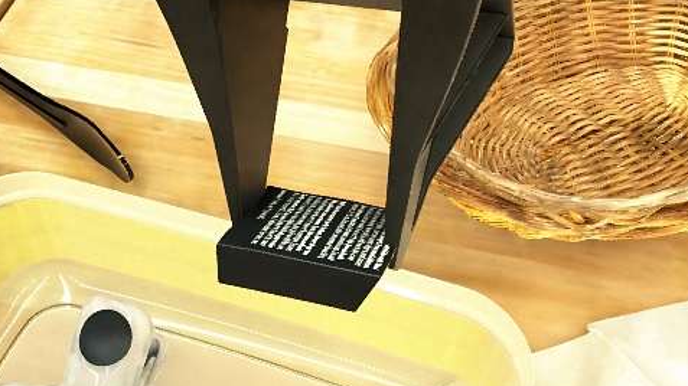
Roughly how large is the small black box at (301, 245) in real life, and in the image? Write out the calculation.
Physical size ≈ 4.7 cm
Edges: (228, 229), (389, 264)
Size in the image = sqrt((389 - 228)^2 + (264 - 229)^2) = 165 px
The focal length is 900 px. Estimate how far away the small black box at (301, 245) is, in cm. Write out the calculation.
Distance = focal length * physical size / size in the image = 900 * 4.7 / 165 = 25.6 cm
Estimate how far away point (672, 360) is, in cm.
39.3
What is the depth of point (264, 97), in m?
0.275
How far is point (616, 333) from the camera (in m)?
0.403
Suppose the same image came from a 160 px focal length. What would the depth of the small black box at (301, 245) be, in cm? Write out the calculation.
Distance = focal length * physical size / size in the image = 160 * 4.7 / 165 = 4.6 cm
